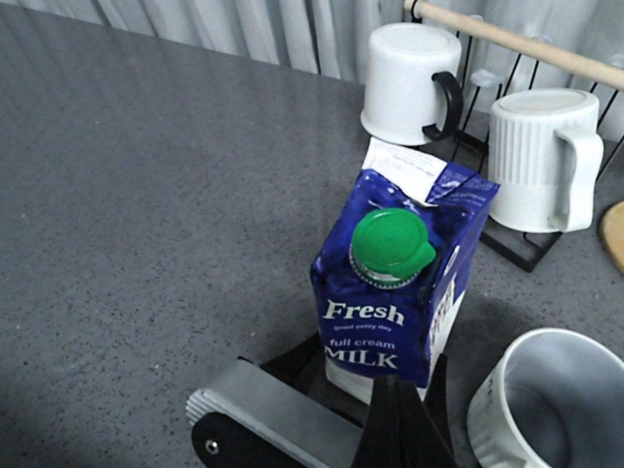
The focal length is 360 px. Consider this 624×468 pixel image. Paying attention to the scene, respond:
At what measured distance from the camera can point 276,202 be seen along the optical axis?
42.9 cm

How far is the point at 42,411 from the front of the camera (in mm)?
319

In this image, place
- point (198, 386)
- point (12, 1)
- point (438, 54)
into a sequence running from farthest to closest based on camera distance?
point (12, 1) > point (198, 386) > point (438, 54)

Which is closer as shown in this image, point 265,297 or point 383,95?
point 383,95

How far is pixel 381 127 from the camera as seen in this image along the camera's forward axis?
0.350 m

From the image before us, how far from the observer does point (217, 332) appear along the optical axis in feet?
1.111

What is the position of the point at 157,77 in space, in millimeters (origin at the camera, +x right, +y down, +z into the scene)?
(-252, -265, 636)

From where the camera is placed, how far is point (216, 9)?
628 mm

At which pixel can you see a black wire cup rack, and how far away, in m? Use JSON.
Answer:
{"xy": [620, 72], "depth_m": 0.228}

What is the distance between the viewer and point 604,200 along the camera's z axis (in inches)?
14.76

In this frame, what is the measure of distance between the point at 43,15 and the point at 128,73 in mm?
373

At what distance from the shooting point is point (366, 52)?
0.525m

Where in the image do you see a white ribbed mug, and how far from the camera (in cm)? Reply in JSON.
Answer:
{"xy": [536, 134], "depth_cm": 23.2}

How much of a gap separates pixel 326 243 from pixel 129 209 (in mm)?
362

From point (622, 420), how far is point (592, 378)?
26 mm

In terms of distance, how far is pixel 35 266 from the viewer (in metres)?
0.409

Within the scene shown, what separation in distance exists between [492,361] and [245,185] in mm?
328

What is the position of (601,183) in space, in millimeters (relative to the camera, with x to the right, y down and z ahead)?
(357, -61, 391)

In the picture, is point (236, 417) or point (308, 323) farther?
point (308, 323)
